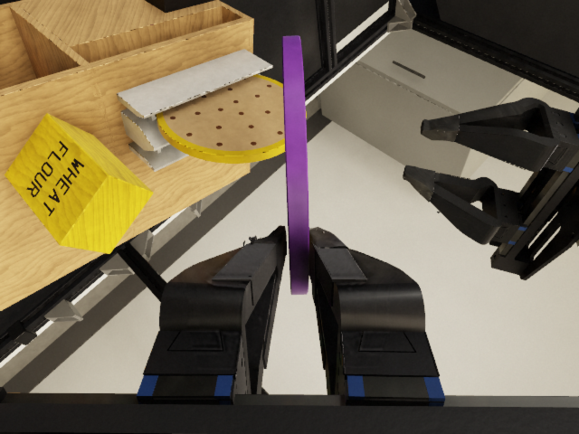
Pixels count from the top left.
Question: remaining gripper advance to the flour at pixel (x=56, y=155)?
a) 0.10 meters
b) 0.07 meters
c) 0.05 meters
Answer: a) 0.10 meters

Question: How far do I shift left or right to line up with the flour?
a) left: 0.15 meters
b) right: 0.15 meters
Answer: a) left: 0.15 meters

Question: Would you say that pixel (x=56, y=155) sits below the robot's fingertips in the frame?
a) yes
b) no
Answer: b) no

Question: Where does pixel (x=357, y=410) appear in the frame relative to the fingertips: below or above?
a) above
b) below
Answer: b) below

